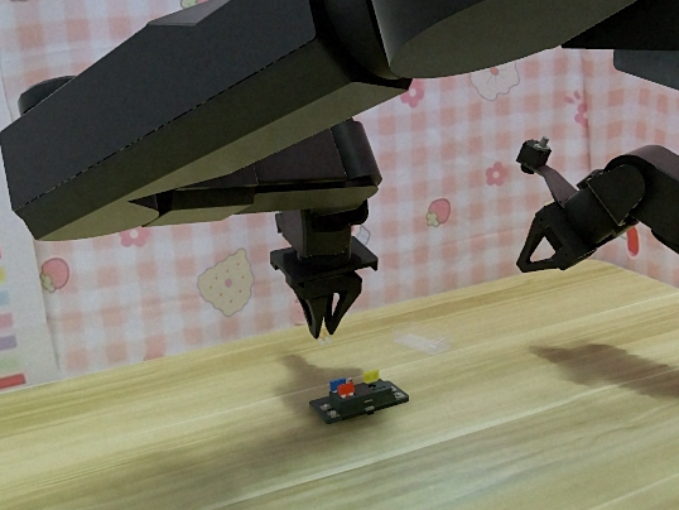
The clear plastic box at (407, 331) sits 104.7cm from the camera.
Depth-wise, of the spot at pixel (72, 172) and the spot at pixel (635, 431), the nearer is the spot at pixel (72, 172).
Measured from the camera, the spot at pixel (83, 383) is 96.0cm away.
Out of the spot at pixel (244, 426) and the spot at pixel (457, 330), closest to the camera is the spot at pixel (244, 426).
